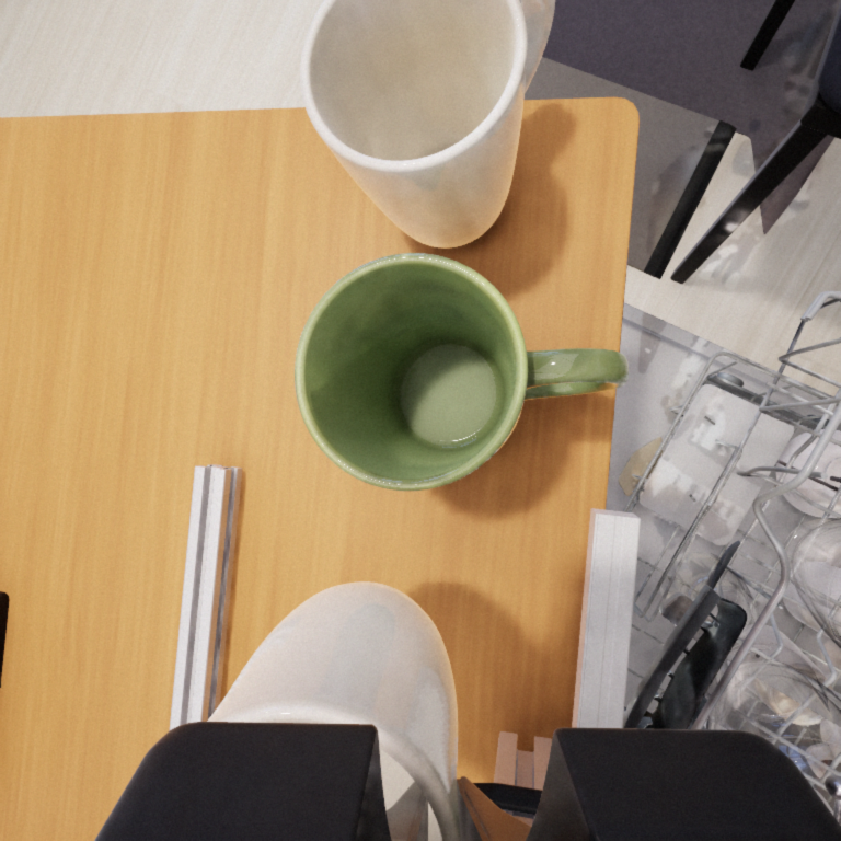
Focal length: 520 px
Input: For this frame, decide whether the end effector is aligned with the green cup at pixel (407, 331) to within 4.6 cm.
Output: no
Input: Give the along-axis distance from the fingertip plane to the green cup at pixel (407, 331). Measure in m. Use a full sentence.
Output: In the gripper's forward direction, the gap from the tips to the green cup at pixel (407, 331) measures 0.16 m.
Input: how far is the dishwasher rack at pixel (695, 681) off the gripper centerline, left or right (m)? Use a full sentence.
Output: The arm's lateral step to align the jaws with the dishwasher rack at pixel (695, 681) is 0.17 m right.
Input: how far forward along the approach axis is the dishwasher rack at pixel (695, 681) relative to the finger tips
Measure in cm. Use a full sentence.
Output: Looking down the gripper's axis, the fingertips are behind the dishwasher rack at pixel (695, 681) by 18 cm.
